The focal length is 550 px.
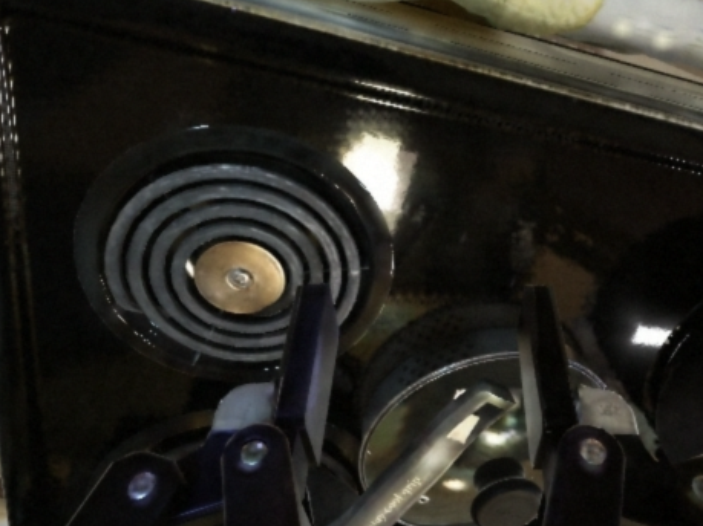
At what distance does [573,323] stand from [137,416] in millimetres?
324

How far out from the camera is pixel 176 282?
351 millimetres

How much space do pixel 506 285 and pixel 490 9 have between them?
0.603 ft

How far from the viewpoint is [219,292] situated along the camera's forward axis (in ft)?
1.168

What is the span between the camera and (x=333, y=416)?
0.433 metres

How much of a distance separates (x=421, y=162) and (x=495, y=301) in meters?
0.121

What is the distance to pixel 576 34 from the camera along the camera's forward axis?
40.5cm

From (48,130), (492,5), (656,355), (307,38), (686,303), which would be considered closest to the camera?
(307,38)

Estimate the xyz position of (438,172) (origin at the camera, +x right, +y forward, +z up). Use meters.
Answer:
(0.054, 0.328, 0.055)

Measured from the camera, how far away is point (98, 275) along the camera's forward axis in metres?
0.354

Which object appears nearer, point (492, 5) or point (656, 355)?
point (492, 5)

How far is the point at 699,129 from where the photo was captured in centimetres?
31.6

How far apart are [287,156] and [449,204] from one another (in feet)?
0.335

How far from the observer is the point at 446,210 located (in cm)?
34.2

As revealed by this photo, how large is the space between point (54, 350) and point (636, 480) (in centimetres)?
37.7

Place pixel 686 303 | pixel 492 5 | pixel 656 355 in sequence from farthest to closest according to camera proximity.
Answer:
pixel 656 355, pixel 686 303, pixel 492 5

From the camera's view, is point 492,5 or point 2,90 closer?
point 2,90

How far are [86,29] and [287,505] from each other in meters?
0.268

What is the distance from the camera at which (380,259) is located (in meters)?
0.356

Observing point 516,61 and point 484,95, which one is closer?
point 484,95

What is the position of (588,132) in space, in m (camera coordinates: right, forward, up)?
(0.143, 0.311, 0.079)

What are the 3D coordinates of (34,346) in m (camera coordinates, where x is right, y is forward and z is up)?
(-0.196, 0.383, -0.052)

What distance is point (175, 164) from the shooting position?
1.071 feet
